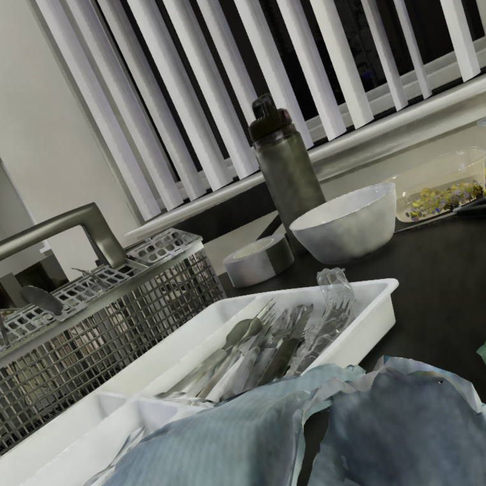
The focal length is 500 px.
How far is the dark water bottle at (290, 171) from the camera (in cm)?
84.0
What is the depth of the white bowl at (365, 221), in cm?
68.7
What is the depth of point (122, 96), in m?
1.267
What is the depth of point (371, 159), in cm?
102.0
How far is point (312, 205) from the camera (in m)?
0.868
